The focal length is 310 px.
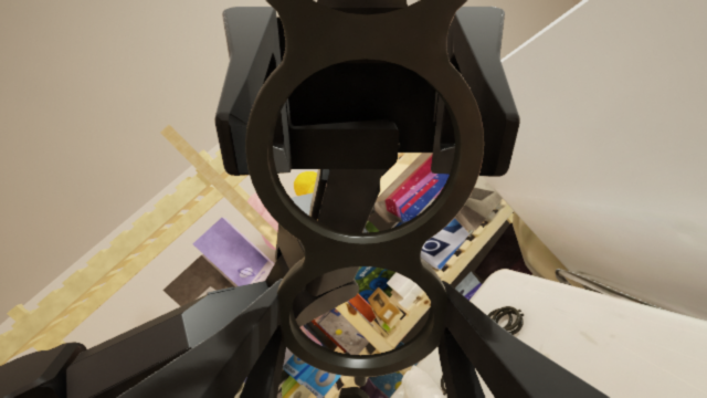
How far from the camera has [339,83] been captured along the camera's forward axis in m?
0.154

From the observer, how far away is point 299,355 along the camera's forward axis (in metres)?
0.103

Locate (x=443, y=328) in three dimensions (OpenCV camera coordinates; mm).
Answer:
(28, 40, 96)

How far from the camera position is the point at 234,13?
0.112m

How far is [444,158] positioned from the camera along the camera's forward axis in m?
0.121

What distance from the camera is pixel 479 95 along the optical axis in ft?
0.269

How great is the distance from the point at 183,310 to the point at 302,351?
356 mm

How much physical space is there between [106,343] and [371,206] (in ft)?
1.179

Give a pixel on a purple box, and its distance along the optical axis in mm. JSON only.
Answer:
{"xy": [223, 236], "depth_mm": 1024}

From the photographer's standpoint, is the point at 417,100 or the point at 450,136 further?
the point at 417,100

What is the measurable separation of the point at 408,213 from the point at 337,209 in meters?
0.933

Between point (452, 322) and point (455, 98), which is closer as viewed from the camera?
point (455, 98)

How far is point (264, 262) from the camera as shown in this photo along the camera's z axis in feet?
3.445

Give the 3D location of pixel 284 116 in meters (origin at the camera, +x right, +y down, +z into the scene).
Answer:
(-0.030, -0.036, 0.134)

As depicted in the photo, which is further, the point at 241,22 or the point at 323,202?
the point at 323,202

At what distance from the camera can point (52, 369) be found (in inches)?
12.96

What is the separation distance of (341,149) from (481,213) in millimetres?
1202

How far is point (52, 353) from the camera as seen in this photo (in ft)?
1.176
